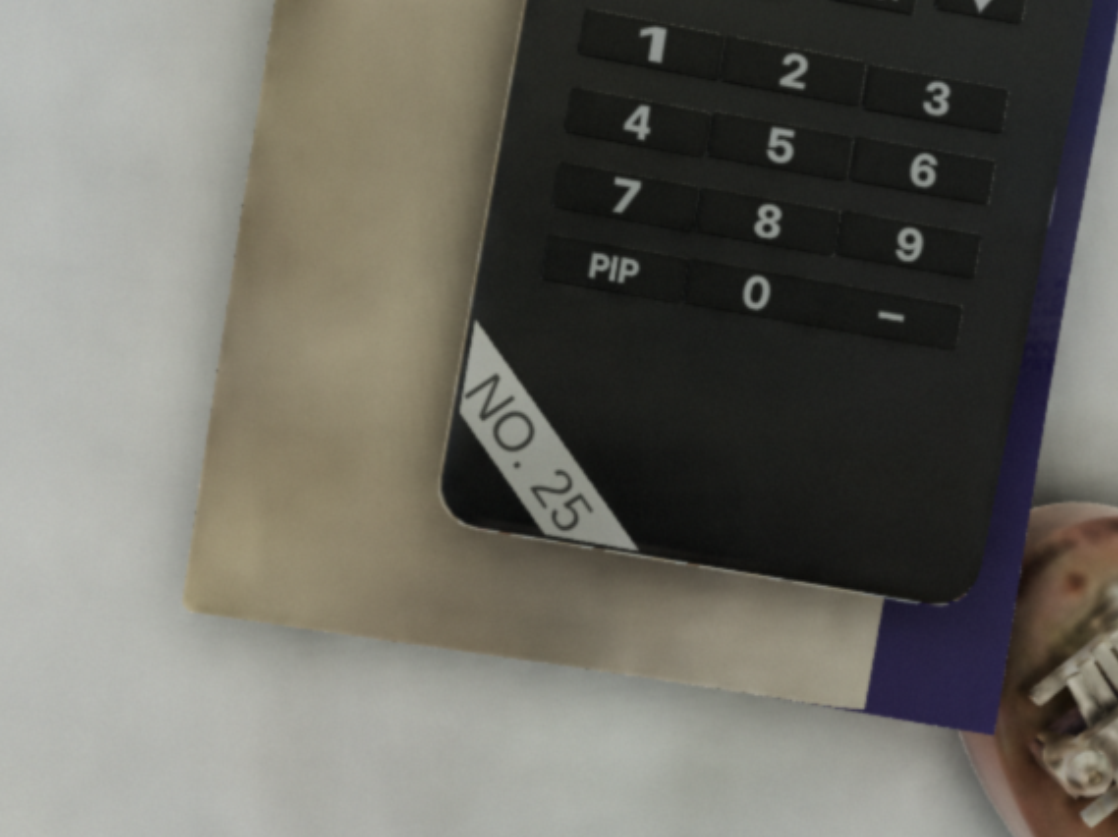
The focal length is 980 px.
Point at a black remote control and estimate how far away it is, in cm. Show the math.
Pixel: (802, 4)
Endpoints: (505, 108), (1050, 207)
Apparent size = √((1050 − 505)² + (207 − 108)²) = 554 px
True size ≈ 5.5 cm
Depth = focal length × true size ÷ apparent size = 980 × 5.5 ÷ 554 = 9.7 cm
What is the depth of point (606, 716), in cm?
15.2
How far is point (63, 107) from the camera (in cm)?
14.6
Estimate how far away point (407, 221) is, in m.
0.120
